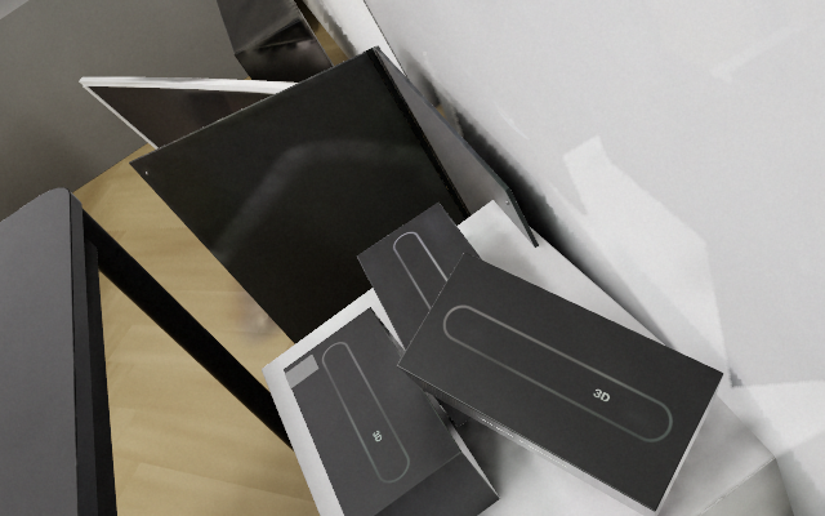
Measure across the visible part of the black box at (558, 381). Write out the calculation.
True size ≈ 20.0 cm
Endpoints: (426, 315), (690, 447)
Apparent size = √((690 - 426)² + (447 - 315)²) = 295 px
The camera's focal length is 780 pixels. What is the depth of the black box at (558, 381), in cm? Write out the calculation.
Distance = focal length × true size / apparent size = 780 × 20.0 / 295 = 52.9 cm
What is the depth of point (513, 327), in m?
0.557
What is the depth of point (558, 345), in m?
0.544
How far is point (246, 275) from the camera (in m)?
1.403
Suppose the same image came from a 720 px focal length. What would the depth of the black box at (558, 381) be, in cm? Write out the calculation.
Distance = focal length × true size / apparent size = 720 × 20.0 / 295 = 48.8 cm
